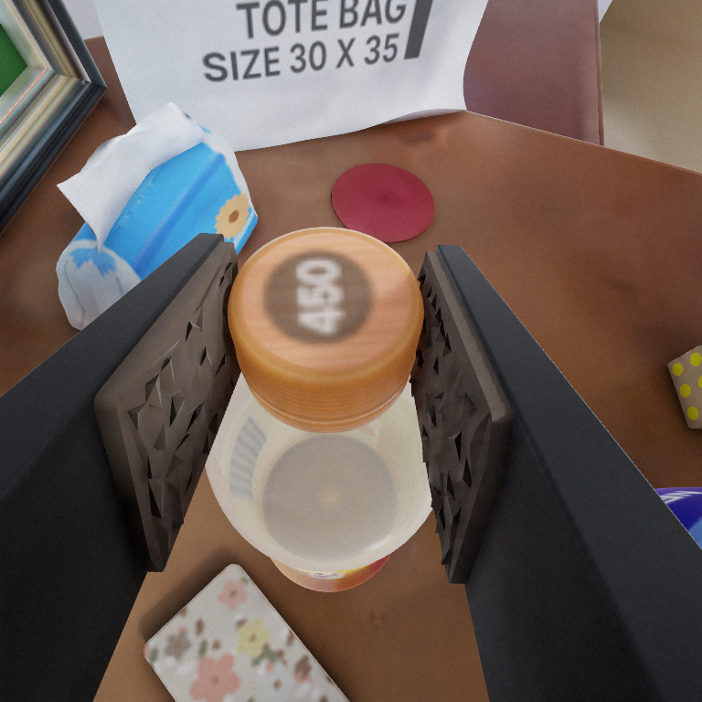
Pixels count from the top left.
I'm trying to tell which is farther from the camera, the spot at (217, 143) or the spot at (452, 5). the spot at (452, 5)
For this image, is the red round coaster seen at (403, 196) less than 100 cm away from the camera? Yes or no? yes
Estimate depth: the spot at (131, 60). approx. 33.4 cm
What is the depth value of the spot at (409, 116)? approx. 46.3 cm
